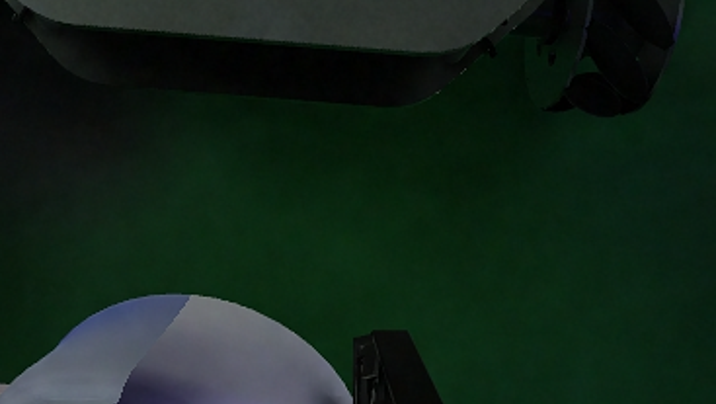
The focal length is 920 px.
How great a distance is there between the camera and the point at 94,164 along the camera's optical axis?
920mm

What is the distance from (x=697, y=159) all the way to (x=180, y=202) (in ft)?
1.74

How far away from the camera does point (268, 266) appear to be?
93.0 cm

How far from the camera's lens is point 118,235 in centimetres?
91.3

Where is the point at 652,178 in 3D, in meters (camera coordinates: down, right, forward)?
(-0.023, 0.297, 0.995)

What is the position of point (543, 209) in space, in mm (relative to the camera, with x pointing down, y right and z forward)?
(9, 186, 975)

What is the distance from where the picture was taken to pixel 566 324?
3.156ft

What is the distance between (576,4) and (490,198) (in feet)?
0.73

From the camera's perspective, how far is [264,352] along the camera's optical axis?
0.16 m

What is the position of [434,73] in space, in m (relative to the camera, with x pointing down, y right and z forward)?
(-0.109, 0.063, 0.805)

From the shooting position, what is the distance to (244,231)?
93.1cm

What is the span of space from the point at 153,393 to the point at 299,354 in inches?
1.73

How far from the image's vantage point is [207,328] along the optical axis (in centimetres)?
15.9

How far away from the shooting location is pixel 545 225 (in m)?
0.97

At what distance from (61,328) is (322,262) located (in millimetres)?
273

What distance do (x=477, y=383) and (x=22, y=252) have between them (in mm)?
478

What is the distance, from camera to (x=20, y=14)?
0.76 m

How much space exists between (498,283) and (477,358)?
7.8 cm
